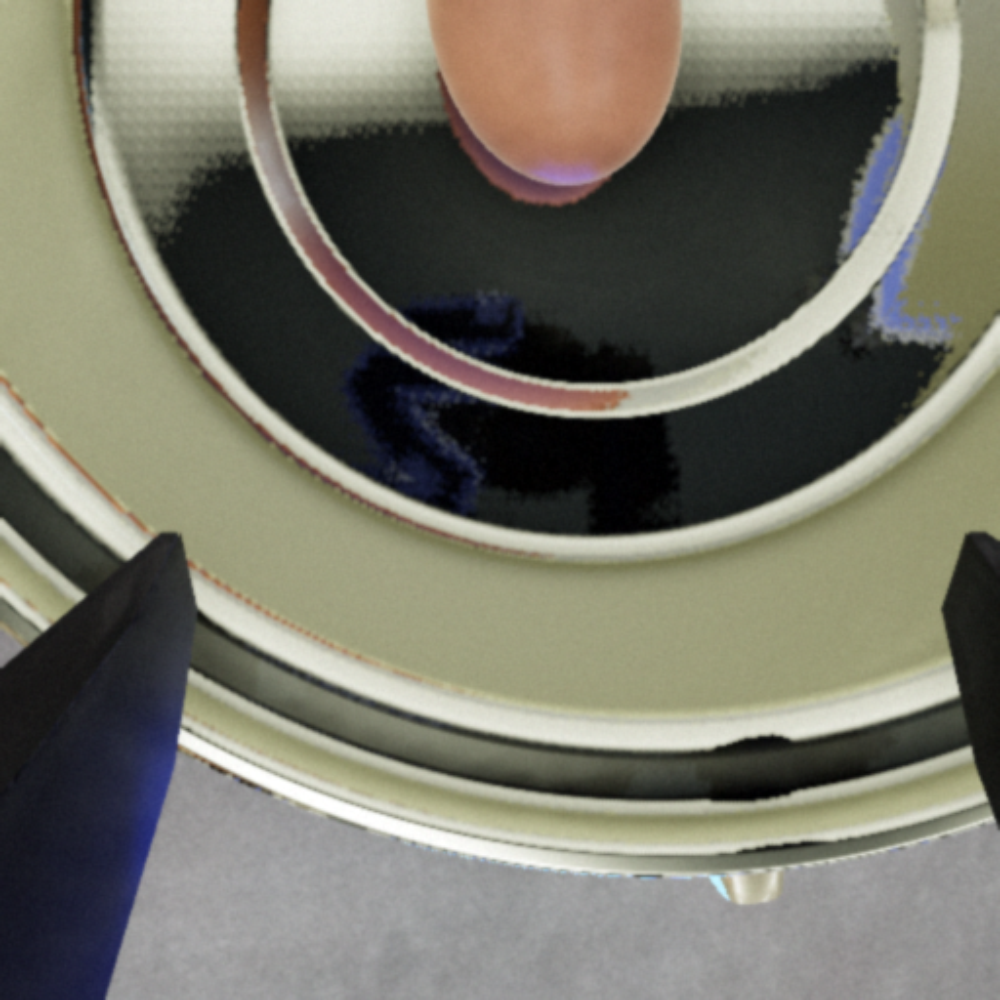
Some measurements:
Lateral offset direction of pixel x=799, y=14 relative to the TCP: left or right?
right
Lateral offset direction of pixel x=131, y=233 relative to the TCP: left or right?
left
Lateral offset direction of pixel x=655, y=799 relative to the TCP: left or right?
right
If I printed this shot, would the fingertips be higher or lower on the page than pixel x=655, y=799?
higher
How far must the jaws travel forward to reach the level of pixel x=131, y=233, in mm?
~119 millimeters
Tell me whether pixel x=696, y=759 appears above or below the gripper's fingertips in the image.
below
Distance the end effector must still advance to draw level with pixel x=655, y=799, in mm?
~11 millimeters
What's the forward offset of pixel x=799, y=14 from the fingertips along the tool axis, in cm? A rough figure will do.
~15 centimeters
